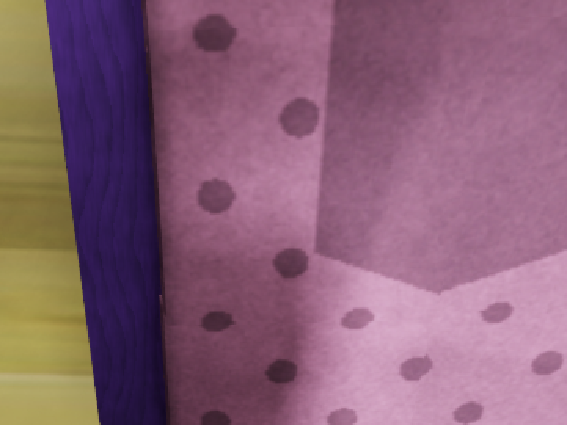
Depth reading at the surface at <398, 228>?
The depth is 10.4 centimeters.
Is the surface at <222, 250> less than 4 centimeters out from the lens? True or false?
false
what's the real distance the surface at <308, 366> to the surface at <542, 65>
About 9.0 centimeters, straight-line.
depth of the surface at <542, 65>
Looks like 9.1 centimeters.
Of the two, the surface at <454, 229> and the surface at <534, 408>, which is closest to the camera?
Going with the surface at <454, 229>.
